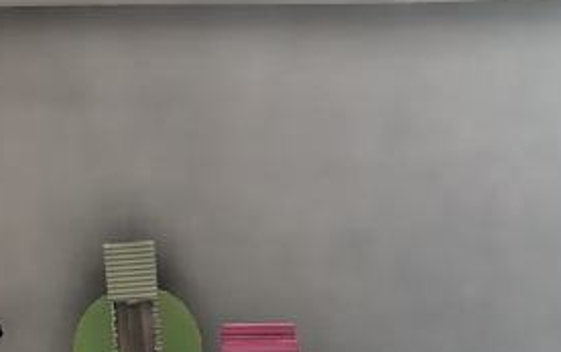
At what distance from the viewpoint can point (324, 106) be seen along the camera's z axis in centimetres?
16.6

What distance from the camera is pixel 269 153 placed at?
164mm

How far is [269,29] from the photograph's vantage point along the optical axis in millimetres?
167

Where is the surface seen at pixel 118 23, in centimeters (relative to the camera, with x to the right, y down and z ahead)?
(-3.4, -3.2, 16.3)

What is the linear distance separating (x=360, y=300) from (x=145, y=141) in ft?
0.181

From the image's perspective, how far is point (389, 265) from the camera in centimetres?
16.3

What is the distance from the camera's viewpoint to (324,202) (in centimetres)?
16.4

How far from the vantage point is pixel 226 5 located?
0.166 m

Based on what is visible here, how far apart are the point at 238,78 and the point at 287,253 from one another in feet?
0.124

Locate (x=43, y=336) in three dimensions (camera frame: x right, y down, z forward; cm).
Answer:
(-4.9, 3.3, 15.6)

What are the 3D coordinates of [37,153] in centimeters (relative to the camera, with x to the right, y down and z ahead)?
(-5.1, -0.5, 15.9)

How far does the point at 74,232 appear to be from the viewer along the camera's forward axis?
0.158 metres

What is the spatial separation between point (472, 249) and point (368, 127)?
33mm

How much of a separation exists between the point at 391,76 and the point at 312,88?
0.017 metres

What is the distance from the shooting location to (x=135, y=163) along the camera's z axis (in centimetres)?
16.1

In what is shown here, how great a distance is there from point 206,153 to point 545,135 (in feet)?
0.232

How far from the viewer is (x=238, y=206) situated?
0.532 ft
